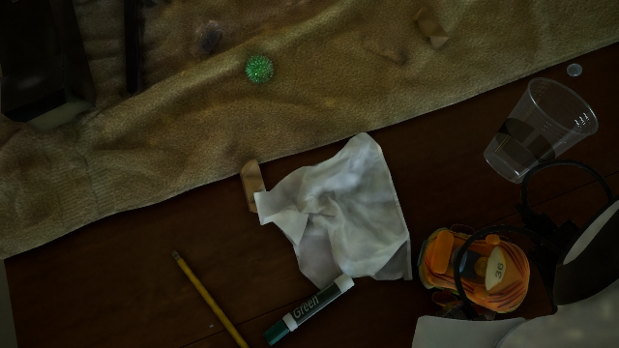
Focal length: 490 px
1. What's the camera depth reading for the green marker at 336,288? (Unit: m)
0.585 m
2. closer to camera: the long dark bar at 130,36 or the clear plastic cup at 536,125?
The clear plastic cup
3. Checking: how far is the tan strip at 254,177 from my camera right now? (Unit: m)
0.644 m
